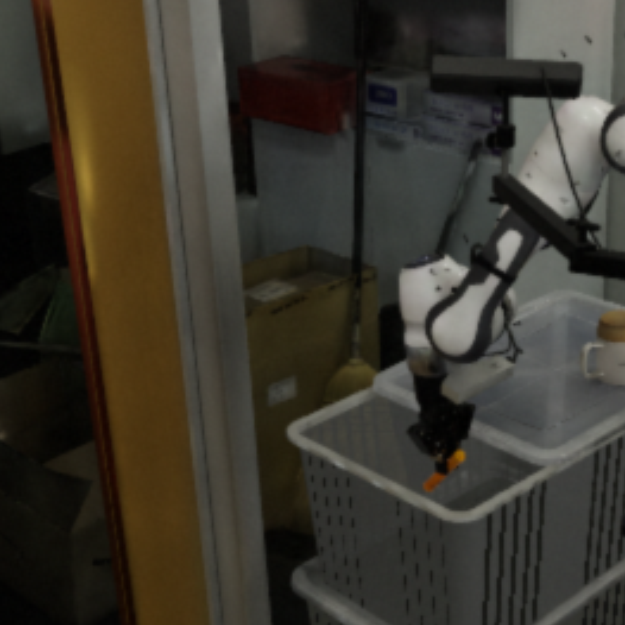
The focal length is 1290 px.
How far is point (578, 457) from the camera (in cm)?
212.2
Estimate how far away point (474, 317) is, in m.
1.839
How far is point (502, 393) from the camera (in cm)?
233.8
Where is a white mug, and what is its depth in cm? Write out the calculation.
Location: (616, 350)
Endpoints: (613, 311), (613, 384)
Size in pixels = 384 − 311 = 73 px
Actual size ≈ 13.1 cm
Depth = focal length × actual size / size in pixels = 1290 × 13.1 / 73 = 231.5 cm
